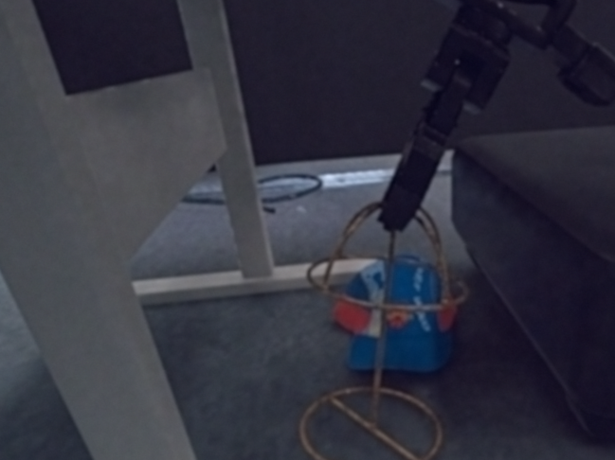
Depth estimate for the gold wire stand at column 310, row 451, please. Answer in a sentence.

The range from the camera to the gold wire stand at column 310, row 451 is 47 centimetres.

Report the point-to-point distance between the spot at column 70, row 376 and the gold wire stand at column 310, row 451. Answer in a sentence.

A string stretched from the spot at column 70, row 376 to the gold wire stand at column 310, row 451 would measure 24 centimetres.

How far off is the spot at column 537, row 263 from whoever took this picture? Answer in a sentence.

The range from the camera to the spot at column 537, row 263 is 47 centimetres.

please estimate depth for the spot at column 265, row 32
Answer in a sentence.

The camera depth at the spot at column 265, row 32 is 186 centimetres.

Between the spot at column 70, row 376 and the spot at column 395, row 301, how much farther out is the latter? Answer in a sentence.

Relative to the spot at column 70, row 376, the spot at column 395, row 301 is further back by 35 centimetres.

